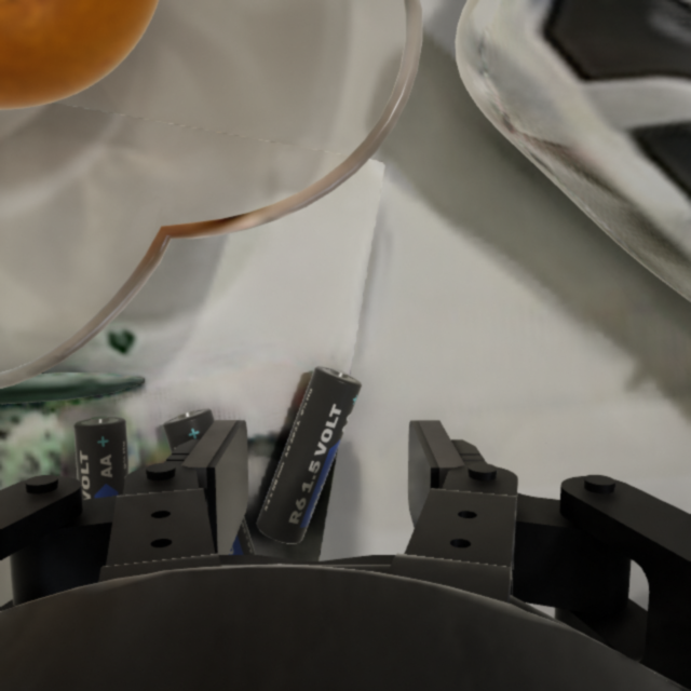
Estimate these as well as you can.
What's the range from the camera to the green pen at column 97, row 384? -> 20 centimetres
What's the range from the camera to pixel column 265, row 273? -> 20 centimetres
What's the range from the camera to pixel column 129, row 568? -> 7 centimetres
